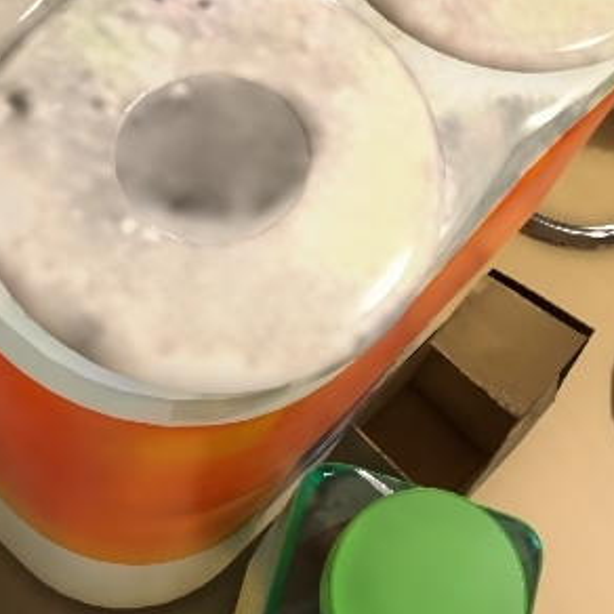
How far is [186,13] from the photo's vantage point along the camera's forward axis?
315 millimetres

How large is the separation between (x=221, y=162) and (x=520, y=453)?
0.335m

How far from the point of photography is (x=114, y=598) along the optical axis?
0.527 meters

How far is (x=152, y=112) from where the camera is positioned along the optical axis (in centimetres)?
30.6

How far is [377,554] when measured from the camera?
1.254 feet

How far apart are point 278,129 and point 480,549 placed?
0.473 ft

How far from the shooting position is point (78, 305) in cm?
28.7

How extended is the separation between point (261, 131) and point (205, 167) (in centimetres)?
1.6

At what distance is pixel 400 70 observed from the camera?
321mm

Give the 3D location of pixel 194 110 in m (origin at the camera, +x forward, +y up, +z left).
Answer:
(0.308, 0.044, 0.025)

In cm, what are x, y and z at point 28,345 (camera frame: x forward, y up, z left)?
(28.9, -0.8, 5.7)

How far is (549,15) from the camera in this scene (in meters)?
0.332

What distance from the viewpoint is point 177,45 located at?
312mm

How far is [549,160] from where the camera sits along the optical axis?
1.115ft

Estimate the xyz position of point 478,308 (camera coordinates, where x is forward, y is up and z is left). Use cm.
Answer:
(47.8, 0.0, -6.0)
